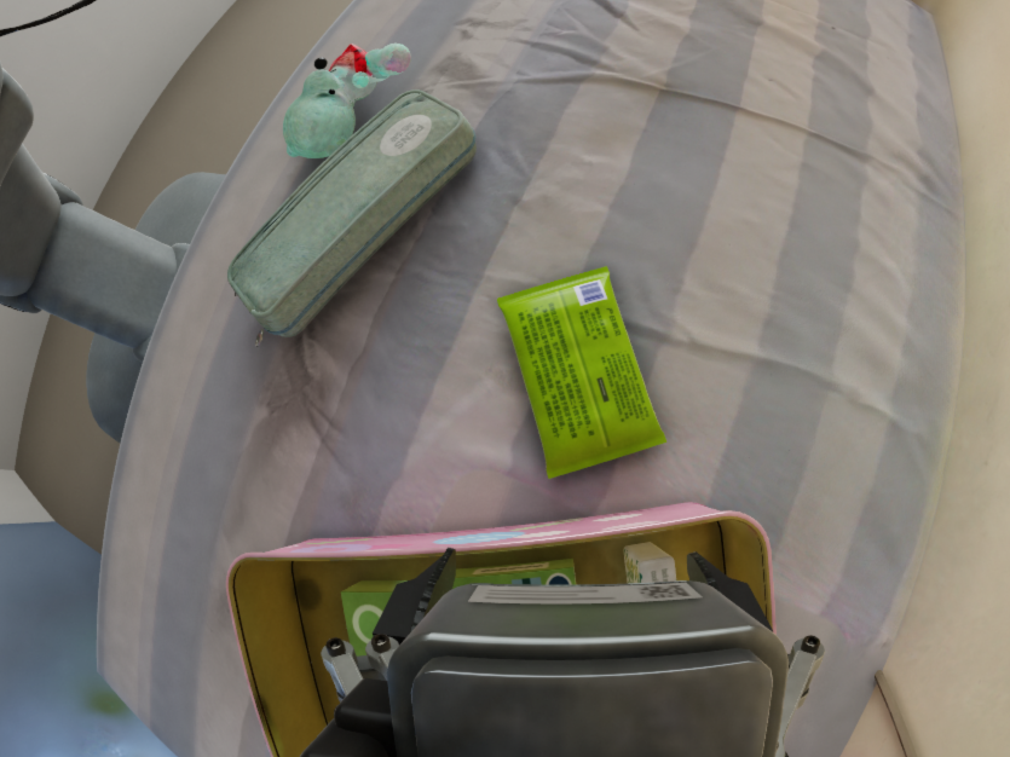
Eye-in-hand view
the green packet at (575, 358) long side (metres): 0.11
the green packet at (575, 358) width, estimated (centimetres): 6
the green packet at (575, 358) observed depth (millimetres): 264
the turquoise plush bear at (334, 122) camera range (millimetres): 275
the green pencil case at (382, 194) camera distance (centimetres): 26
